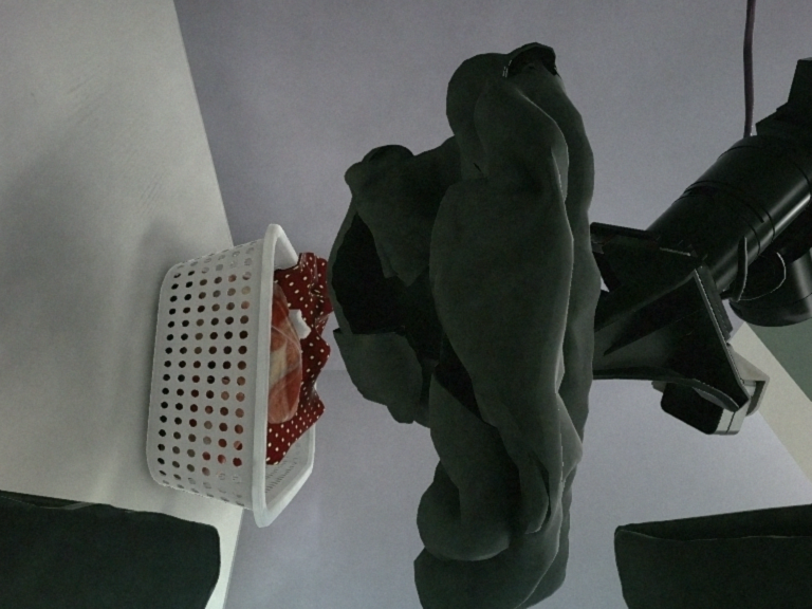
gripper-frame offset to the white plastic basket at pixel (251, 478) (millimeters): left 126, down 156, forward 244
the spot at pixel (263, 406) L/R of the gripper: left
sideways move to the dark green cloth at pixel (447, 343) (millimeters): right 11
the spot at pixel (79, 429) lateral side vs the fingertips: left
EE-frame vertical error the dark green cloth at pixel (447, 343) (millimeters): up 20
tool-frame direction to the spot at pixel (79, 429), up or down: down
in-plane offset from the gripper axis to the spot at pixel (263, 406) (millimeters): left 116, down 100
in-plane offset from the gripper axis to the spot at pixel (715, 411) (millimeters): right 192, down 68
